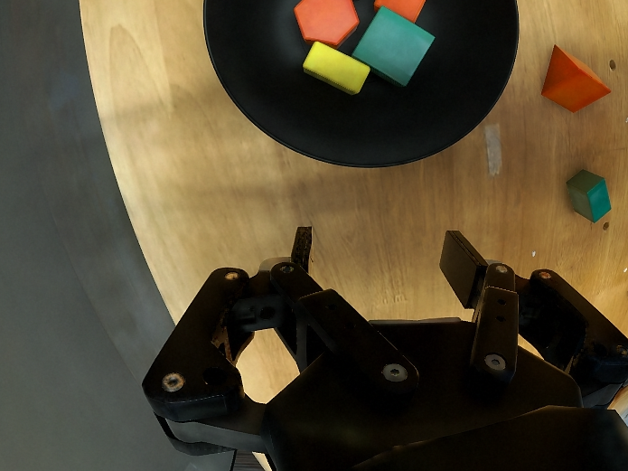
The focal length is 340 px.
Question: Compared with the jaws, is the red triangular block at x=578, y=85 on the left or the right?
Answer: right

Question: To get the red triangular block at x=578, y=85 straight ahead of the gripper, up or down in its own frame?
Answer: up

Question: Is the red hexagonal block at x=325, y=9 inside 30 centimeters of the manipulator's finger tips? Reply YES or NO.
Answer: YES

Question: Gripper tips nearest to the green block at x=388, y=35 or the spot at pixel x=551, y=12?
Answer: green block at x=388, y=35

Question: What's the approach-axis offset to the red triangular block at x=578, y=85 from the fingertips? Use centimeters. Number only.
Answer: 5.7

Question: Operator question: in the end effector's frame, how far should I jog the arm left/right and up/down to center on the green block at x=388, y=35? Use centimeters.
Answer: right: 1.2 / up: 10.7

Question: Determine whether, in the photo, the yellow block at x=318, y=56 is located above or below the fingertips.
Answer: above

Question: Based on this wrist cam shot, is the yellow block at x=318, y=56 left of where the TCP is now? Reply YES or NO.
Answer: YES

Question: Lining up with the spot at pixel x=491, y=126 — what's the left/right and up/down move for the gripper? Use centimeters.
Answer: right: 10.2 / up: 5.2

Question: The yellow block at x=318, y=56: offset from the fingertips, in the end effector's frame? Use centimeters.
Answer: left: 3.0 / up: 9.3 / forward: 5.4

